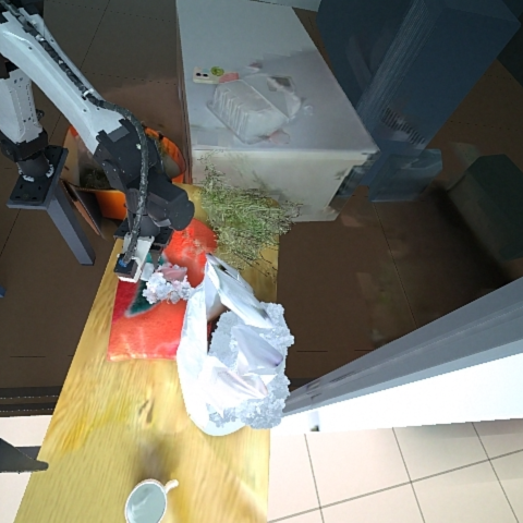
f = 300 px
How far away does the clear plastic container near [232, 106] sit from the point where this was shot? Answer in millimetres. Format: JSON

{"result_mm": 941}

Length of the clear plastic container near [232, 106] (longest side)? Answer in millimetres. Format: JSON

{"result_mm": 219}

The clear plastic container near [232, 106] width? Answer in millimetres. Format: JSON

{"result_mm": 142}

